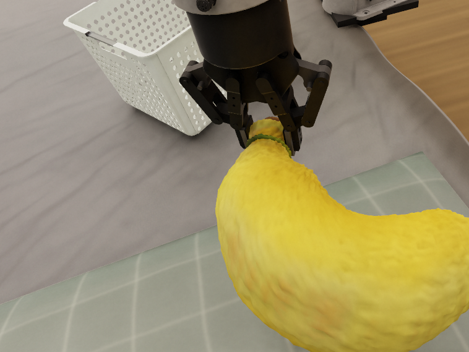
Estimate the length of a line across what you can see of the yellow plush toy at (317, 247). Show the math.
True size ≈ 20.3 cm
Edge pixels: (217, 195), (456, 320)
Size in the image = √((456 - 217)² + (320 - 195)²) = 270 px
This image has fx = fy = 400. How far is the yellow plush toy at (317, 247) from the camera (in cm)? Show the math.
Distance = focal length × true size / size in the image = 400 × 20.3 / 270 = 30.1 cm
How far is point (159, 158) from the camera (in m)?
0.763
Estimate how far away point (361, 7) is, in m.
0.955
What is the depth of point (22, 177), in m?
0.783
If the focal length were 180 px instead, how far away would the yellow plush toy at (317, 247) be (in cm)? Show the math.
Distance = focal length × true size / size in the image = 180 × 20.3 / 270 = 13.5 cm
